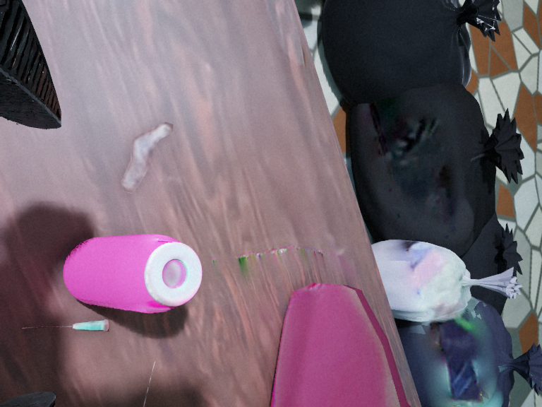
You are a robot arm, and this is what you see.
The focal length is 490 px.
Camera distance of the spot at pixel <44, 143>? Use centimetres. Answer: ~29.8 centimeters
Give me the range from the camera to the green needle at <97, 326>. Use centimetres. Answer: ~30.3 centimeters
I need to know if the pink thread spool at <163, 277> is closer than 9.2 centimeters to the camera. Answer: nope
